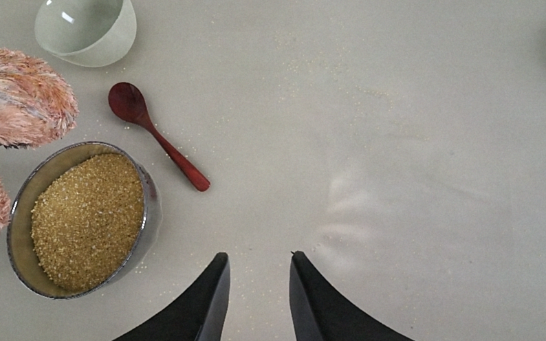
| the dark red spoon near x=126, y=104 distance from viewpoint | 32.8 cm |
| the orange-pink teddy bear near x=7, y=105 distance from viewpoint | 14.0 cm |
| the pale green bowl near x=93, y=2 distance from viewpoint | 35.8 cm |
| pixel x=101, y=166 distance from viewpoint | 26.5 cm |
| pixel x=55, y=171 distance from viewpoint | 26.0 cm |
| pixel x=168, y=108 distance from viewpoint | 32.3 cm |
